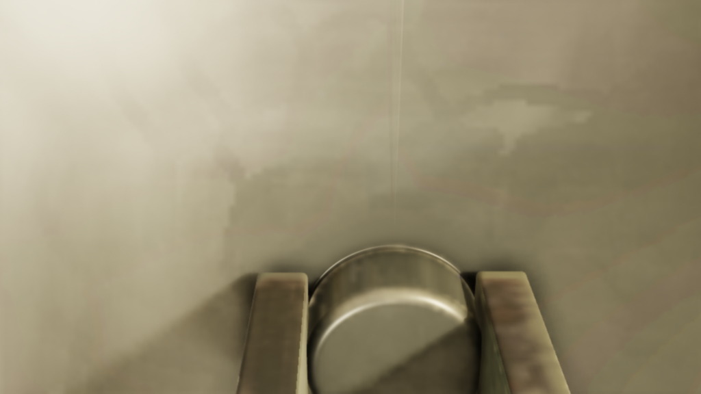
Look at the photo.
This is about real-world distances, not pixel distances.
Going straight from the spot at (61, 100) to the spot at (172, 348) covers 42 millimeters.
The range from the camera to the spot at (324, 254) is 120 millimeters.
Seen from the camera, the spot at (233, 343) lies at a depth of 127 millimeters.
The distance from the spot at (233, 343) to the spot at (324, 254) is 21 millimeters.
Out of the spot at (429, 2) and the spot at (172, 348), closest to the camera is the spot at (429, 2).
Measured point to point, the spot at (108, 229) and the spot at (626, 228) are 74 millimeters apart.
